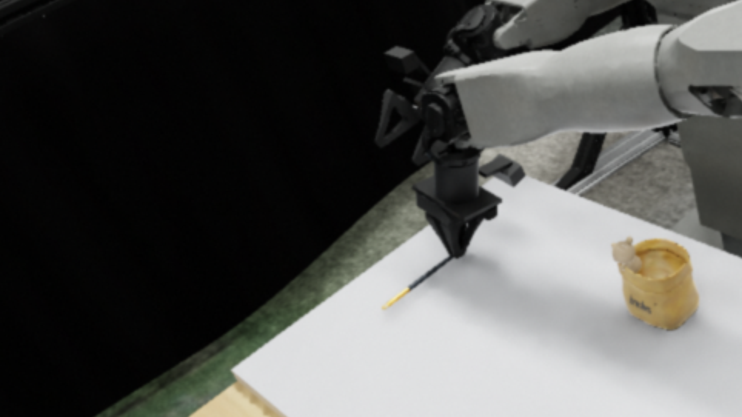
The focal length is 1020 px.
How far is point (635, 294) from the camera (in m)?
1.159
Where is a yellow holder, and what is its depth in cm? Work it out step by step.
Location: (656, 299)
Opposite edges: (646, 240), (671, 330)
Apparent size = sqrt((671 - 646)**2 + (330 - 240)**2) = 93 px
Actual size ~ 10.8 cm
Depth = focal length * actual size / apparent size = 1020 * 10.8 / 93 = 118.5 cm
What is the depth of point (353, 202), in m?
2.480
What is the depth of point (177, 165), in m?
2.090
